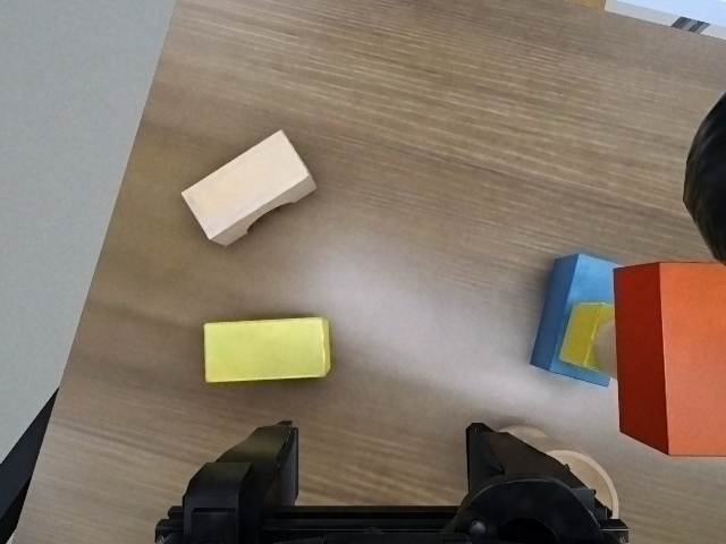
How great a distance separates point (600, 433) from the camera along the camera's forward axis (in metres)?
0.27

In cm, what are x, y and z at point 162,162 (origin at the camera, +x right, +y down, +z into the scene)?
(-11.5, -6.3, 28.2)

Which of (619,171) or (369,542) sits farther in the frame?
(619,171)

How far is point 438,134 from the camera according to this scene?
0.28 meters

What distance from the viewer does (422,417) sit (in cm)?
26.9

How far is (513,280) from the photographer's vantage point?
0.27 m

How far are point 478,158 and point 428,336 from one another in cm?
10.5

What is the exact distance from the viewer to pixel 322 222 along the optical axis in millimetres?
278

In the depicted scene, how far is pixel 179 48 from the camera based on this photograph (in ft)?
0.94

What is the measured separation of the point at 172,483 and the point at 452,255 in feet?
0.65

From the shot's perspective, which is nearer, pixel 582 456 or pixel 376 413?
pixel 582 456

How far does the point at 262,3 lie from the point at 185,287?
0.564 feet

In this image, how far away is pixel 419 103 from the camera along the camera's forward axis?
0.28m

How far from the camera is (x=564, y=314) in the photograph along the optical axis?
0.24 metres

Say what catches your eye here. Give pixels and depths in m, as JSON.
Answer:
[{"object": "yellow cube", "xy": [580, 328], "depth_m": 0.226}, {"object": "natural wood arch block", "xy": [284, 179], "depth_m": 0.251}, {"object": "long yellow block", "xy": [270, 360], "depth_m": 0.245}]

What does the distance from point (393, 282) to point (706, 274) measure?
0.496 ft

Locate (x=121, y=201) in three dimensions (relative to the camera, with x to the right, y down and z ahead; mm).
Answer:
(-138, -41, 281)

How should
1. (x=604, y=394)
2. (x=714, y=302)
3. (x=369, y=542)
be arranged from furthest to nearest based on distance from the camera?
1. (x=604, y=394)
2. (x=714, y=302)
3. (x=369, y=542)
